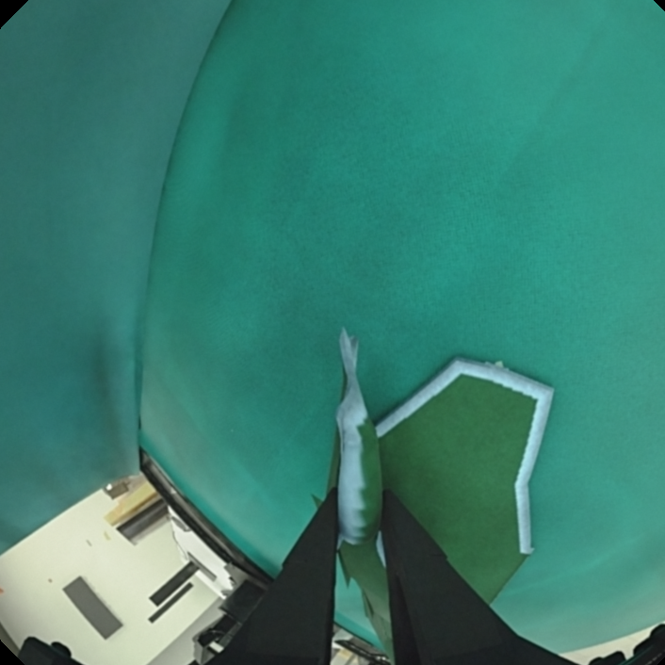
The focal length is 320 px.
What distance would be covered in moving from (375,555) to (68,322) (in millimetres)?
343

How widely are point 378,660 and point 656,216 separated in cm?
89.9

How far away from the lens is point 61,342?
253 mm

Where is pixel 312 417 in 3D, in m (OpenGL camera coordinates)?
(-0.015, -0.063, -0.228)

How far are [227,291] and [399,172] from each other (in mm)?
152

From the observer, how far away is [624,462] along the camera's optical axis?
0.379ft

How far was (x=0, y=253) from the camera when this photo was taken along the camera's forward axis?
146mm

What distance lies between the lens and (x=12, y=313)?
0.182m

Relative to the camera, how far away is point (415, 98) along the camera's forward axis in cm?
11.9

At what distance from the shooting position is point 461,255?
0.451 ft

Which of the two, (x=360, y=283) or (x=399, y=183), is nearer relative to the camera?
(x=399, y=183)

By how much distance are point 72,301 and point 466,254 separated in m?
0.343

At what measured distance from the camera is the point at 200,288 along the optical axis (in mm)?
246

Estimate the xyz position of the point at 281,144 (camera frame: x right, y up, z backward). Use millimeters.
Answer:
(-31, 112, -164)

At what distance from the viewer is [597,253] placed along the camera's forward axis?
10.2 centimetres

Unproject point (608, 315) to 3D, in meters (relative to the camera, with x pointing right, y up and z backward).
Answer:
(0.127, 0.008, -0.107)

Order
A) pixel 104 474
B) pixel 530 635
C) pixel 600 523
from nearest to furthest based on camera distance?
pixel 600 523 → pixel 530 635 → pixel 104 474

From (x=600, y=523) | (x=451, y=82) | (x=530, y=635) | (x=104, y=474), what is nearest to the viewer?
(x=451, y=82)

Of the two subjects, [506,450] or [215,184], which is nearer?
[506,450]

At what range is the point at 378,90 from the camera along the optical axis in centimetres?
12.6

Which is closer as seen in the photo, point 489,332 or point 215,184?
point 489,332

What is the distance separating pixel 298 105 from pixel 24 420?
1.440 ft

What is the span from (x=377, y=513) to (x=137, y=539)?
4.867 ft
